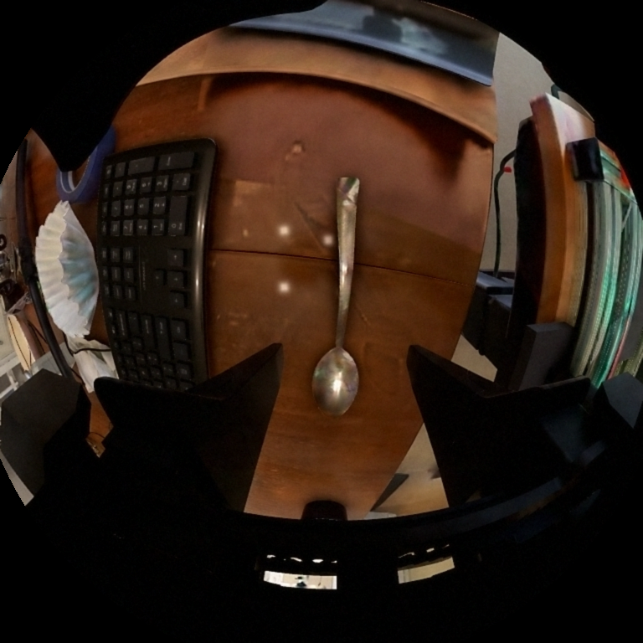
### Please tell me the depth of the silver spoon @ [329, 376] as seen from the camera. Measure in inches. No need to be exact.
around 9 inches

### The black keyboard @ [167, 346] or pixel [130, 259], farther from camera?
the black keyboard @ [167, 346]

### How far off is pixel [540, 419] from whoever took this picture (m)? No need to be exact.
around 0.04 meters

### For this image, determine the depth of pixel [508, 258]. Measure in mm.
around 848 millimeters

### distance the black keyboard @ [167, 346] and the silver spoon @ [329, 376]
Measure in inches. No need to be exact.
around 6 inches

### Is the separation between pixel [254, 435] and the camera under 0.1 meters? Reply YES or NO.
YES

